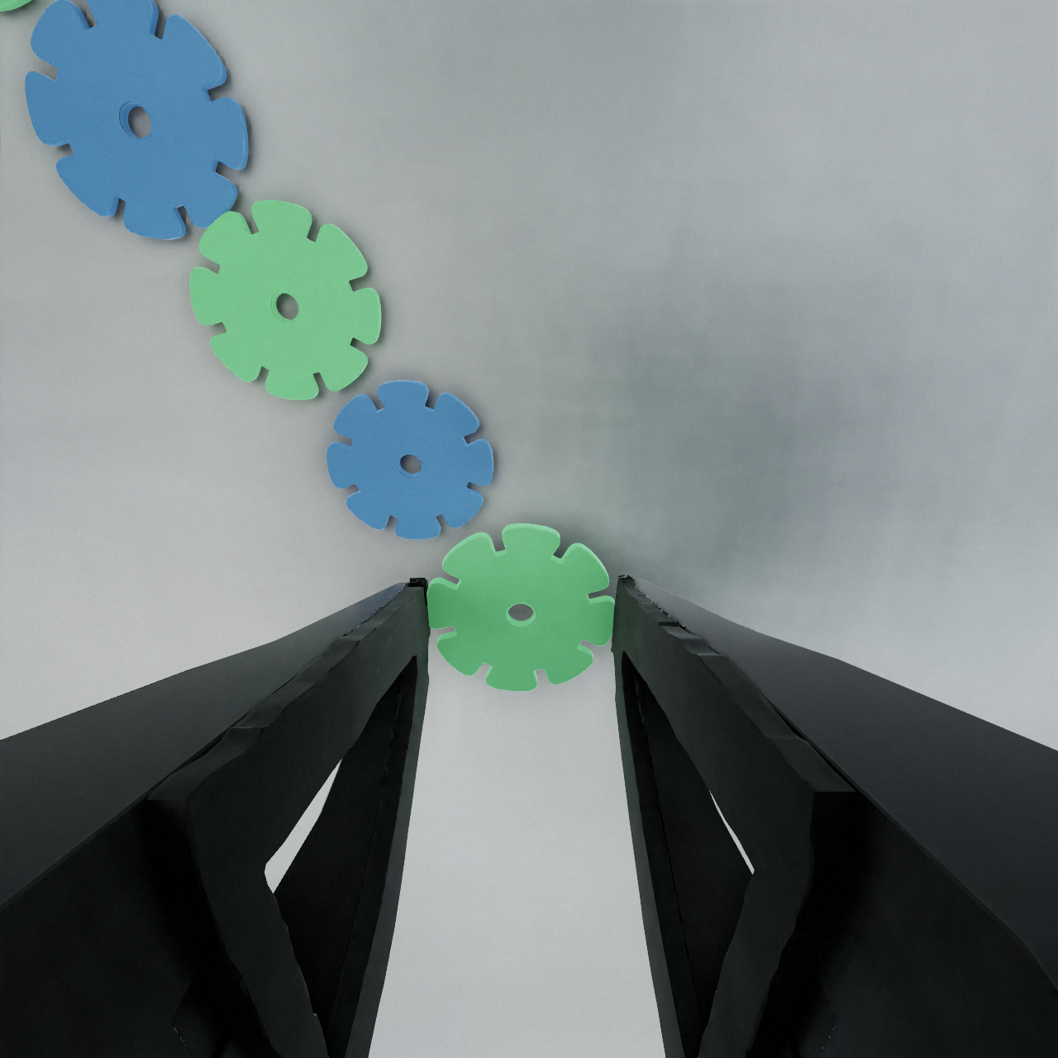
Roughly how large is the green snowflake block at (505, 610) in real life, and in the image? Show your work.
Physical span ≈ 3.1 cm
Edge pixels: (436, 628), (608, 585)
Apparent span = √((608 - 436)² + (628 - 585)²) = 177 px
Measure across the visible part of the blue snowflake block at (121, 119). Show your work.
Physical span ≈ 3.4 cm
Edge pixels: (30, 119), (245, 119)
Apparent span = 245 - 30 = 215 px
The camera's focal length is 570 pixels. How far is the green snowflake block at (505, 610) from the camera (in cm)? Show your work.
Depth = focal length · physical span / apparent span = 570 · 3.1 / 177 = 10.0 cm
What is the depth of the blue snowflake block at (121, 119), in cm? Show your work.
Depth = focal length · physical span / apparent span = 570 · 3.4 / 215 = 9.0 cm
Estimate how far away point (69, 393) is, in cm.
11.0
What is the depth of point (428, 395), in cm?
11.1
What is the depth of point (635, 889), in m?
0.176
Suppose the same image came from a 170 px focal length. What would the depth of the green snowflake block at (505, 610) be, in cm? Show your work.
Depth = focal length · physical span / apparent span = 170 · 3.1 / 177 = 3.0 cm
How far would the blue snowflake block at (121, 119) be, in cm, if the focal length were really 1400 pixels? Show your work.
Depth = focal length · physical span / apparent span = 1400 · 3.4 / 215 = 22.1 cm
